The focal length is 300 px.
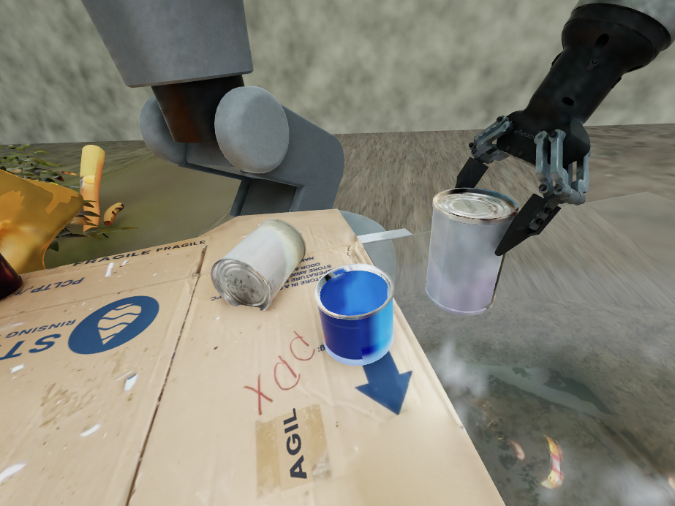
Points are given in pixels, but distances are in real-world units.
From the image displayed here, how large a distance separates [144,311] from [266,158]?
304 millimetres

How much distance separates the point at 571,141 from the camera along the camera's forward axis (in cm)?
21.8

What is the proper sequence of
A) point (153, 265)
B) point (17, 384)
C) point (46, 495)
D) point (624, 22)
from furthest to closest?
point (153, 265)
point (17, 384)
point (46, 495)
point (624, 22)

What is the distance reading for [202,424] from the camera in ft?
0.80

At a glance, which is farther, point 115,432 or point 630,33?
point 115,432

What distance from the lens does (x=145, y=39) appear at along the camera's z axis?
41.3 centimetres

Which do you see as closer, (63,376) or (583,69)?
(583,69)

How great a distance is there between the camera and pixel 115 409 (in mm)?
264

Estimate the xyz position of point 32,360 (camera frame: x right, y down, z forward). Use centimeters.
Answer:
(-31.1, 11.0, 32.4)

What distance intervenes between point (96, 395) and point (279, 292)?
0.19m

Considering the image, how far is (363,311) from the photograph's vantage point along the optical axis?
319 mm

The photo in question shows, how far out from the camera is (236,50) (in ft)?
1.61

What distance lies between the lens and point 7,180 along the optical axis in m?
0.62

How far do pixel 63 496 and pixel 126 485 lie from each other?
1.63 inches

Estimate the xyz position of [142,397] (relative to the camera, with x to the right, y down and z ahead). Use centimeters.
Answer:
(-16.8, 12.4, 27.1)

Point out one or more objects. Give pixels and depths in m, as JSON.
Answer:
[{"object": "bare grey can", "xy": [246, 269], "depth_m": 0.322}, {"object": "open blue can", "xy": [360, 322], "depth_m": 0.237}]

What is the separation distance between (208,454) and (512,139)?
1.190 ft

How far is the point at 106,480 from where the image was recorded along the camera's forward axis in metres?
0.22
